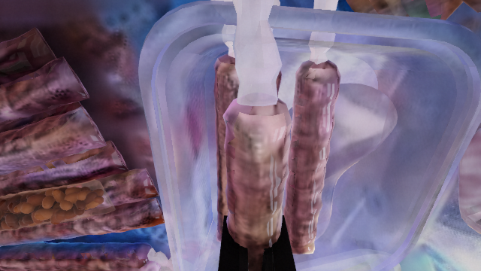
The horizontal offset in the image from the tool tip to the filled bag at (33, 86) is 4.2 in to the left.
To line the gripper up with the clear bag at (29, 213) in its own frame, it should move 4.9 in to the left and 0.6 in down.
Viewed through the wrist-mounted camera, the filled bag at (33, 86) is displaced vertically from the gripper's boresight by 2.1 in up.
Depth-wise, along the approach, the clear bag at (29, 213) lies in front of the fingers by 1.2 in.
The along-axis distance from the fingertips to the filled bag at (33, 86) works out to 1.8 in.
